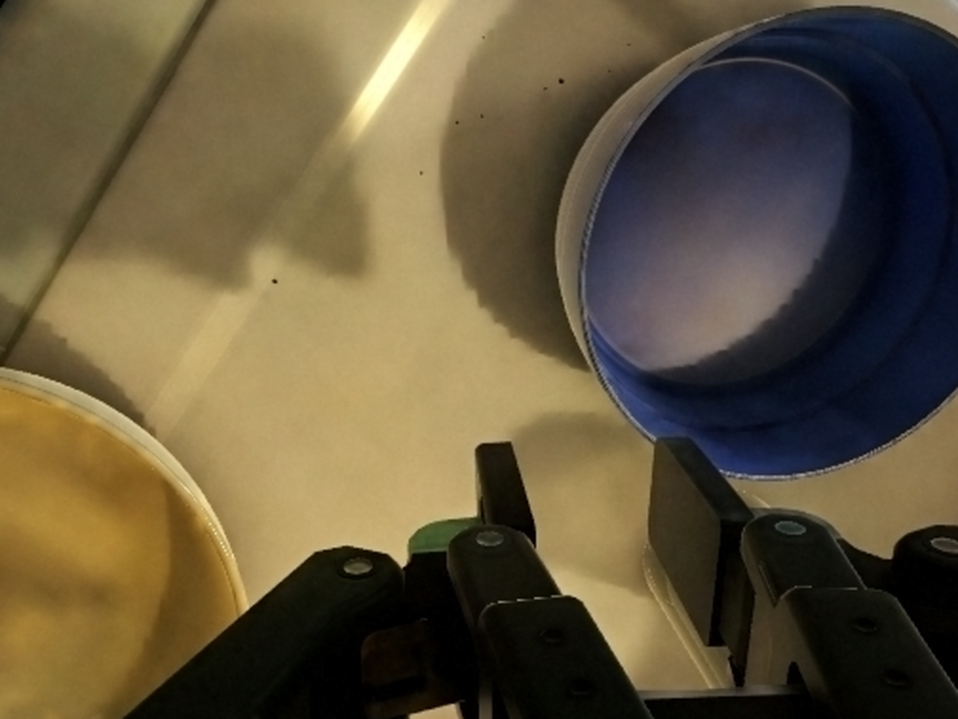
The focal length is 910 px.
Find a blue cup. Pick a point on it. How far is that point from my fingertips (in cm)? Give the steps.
Where the fingertips would meet: pixel (580, 486), depth ≈ 17.1 cm
Blue cup: pixel (856, 187), depth ≈ 24.9 cm
Ahead = object depth - fingertip depth = 24.9 - 17.1 = 7.8 cm
Right of the fingertips ≈ 9.0 cm
Down from the fingertips ≈ -7.9 cm
Total distance = √(ahead² + right² + down²) = √(7.8² + 9.0² + (-7.9)²) = 14.3 cm
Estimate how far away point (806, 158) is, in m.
0.25
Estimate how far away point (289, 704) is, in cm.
10.1
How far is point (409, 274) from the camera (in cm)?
25.3
